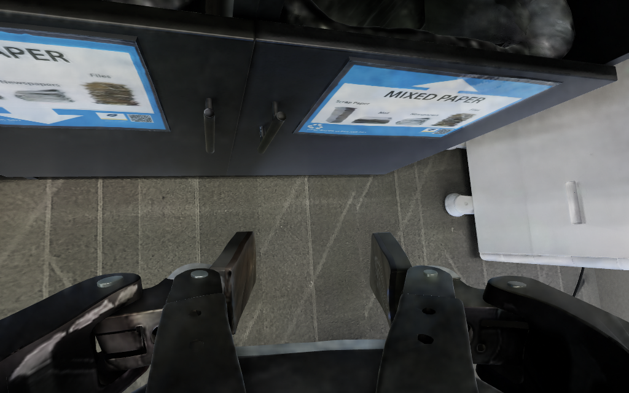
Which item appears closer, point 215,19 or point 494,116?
point 215,19

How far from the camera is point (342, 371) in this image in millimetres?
53

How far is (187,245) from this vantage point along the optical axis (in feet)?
2.89

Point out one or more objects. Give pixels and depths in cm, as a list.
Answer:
- mixed paper cabinet door (314, 121): 49.2 cm

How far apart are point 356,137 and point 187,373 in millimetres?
572

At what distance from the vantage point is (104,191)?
83.9 cm

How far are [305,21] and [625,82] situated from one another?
0.77 m

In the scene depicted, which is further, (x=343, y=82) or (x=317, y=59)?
(x=343, y=82)

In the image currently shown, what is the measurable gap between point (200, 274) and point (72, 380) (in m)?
0.03

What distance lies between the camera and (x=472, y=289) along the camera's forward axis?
90mm

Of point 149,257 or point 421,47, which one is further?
point 149,257

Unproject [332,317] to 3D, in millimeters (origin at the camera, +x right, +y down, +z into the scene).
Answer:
(51, 351, 976)

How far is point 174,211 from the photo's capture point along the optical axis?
0.88 m

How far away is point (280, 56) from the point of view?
1.039 feet

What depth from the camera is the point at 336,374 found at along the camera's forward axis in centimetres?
5.3

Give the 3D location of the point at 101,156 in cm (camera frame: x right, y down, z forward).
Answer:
(-38.6, -7.3, 60.8)

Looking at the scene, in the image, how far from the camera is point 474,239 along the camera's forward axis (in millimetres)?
1170

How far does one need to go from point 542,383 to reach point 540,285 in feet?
0.07
